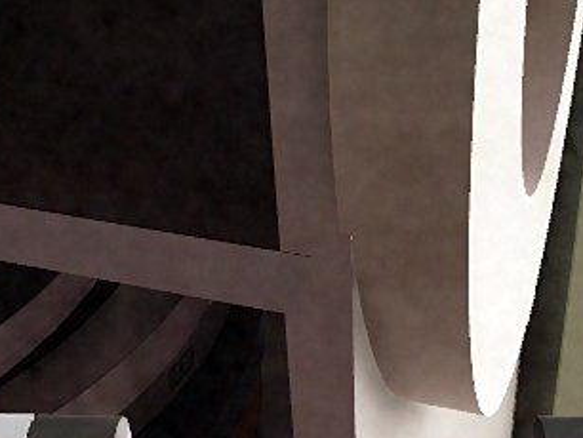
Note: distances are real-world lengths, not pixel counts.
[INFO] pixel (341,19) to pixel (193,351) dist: 29.5cm
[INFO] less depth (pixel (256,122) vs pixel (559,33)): Pixel (256,122)
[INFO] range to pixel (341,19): 18.7cm
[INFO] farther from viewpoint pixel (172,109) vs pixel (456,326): Pixel (172,109)
